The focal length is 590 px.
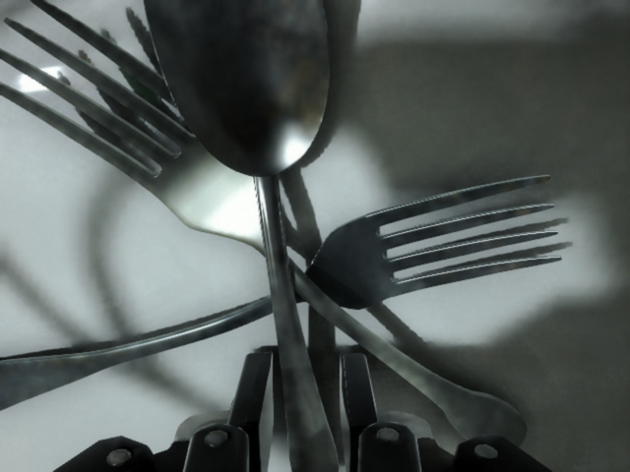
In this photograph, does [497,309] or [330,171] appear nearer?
[330,171]

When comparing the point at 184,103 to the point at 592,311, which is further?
the point at 592,311

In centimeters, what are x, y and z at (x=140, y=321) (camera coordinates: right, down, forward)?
(-4.8, 2.3, 16.2)

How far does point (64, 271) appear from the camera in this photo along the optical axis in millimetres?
154

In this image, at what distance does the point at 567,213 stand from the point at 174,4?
0.10 meters

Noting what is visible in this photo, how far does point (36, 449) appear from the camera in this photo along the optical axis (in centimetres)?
18.6

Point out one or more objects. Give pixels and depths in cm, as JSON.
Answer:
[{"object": "fork", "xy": [353, 268], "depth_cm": 15.1}, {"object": "spoon", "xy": [252, 102], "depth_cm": 12.9}]

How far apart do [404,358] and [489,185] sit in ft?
0.17

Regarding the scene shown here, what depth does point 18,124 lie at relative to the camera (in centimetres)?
13.4

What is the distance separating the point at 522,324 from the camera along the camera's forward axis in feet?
0.55

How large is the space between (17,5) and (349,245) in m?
0.09

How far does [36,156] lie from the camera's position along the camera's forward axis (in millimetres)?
138

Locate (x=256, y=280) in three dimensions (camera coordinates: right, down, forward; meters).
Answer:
(-0.015, 0.012, 0.157)

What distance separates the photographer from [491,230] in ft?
0.50

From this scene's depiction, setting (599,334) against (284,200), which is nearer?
(284,200)

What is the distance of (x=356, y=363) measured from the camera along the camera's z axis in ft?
0.51

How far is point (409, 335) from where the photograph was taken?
0.17 meters

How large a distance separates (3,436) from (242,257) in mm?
100
